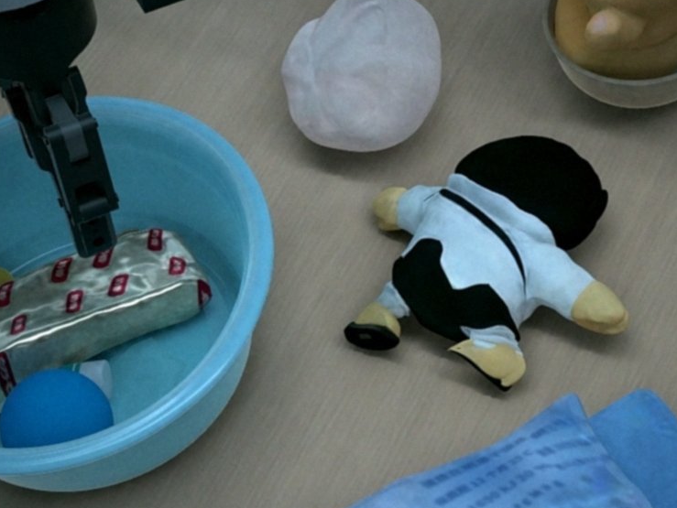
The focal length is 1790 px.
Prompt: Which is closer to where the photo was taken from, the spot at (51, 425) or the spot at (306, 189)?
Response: The spot at (51, 425).

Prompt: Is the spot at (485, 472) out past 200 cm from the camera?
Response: No.

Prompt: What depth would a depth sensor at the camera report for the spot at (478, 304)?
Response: 98.0 cm.

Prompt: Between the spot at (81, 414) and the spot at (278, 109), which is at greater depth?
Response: The spot at (278, 109).

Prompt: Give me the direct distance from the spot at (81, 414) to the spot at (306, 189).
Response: 22.0 cm.

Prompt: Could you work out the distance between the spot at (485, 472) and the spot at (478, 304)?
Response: 14.1 cm.

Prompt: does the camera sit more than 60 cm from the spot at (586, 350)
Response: Yes.

